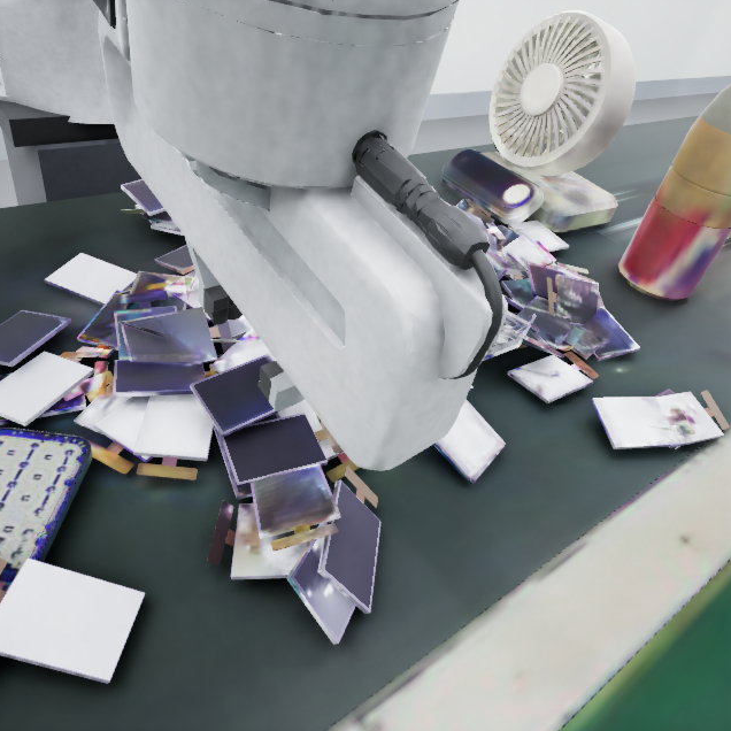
The loose screen @ <152, 376> and the spot at pixel <61, 58>: which is further from the camera?
the spot at pixel <61, 58>
Please give distance of the loose screen @ <152, 376> from the white desk fan @ <562, 98>.
around 41.0cm
Depth to the spot at pixel <445, 208>, please.
around 14.6cm
Between the white desk fan @ <562, 98> and the spot at pixel <54, 554>, what's closest to the camera?
the spot at pixel <54, 554>
Need to know the nearer one: the spot at pixel <617, 236> or the spot at pixel <0, 708>.
the spot at pixel <0, 708>
Depth to the spot at pixel <602, 25>, please.
around 48.1cm
how far apart the spot at pixel <445, 208> and the spot at pixel <602, 25>
around 44.4cm
